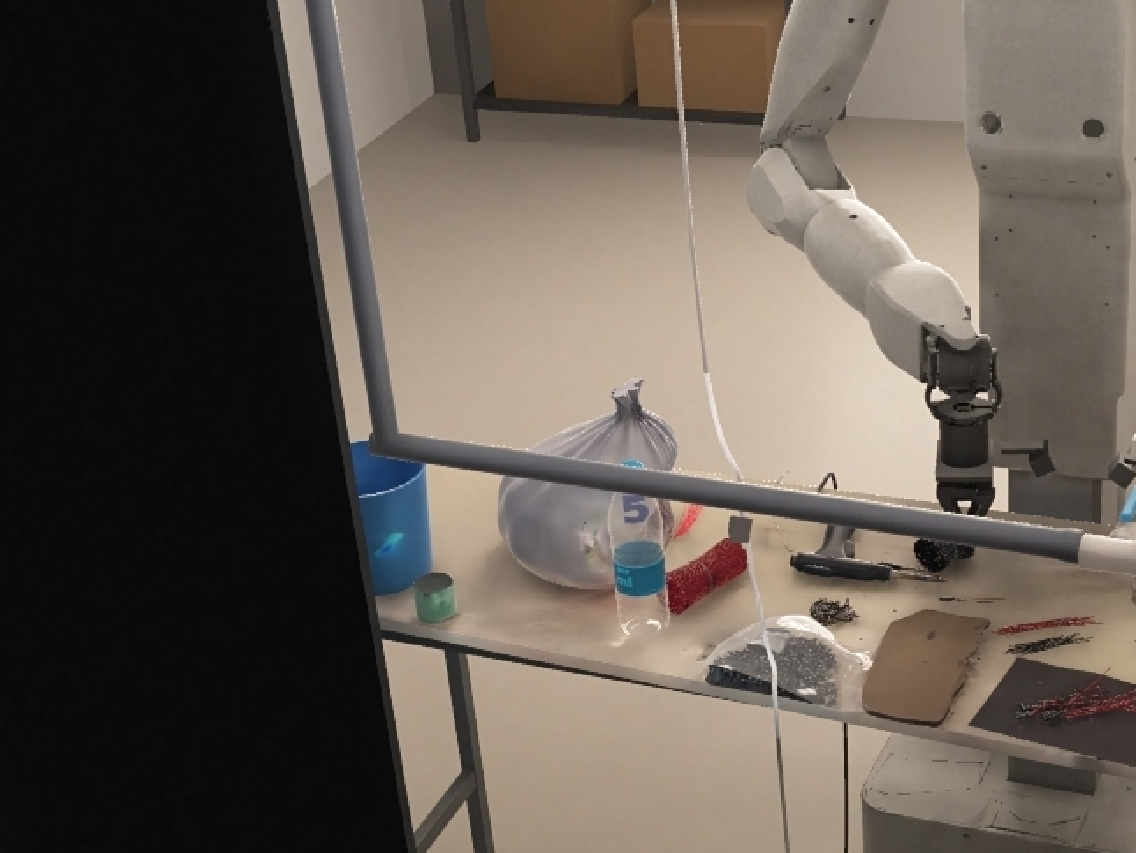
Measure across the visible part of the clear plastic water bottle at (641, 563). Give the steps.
Actual size ≈ 6.1 cm
Endpoints: (613, 566), (664, 562)
Apparent size = √((664 - 613)² + (566 - 562)²) = 51 px
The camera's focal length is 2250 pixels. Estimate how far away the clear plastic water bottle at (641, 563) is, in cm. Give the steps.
Depth = focal length · actual size / apparent size = 2250 · 6.1 / 51 = 269.1 cm
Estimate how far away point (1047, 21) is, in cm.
256.0
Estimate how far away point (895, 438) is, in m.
4.631
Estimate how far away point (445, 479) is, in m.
3.151
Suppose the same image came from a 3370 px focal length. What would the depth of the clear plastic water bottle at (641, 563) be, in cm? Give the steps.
Depth = focal length · actual size / apparent size = 3370 · 6.1 / 51 = 403.1 cm
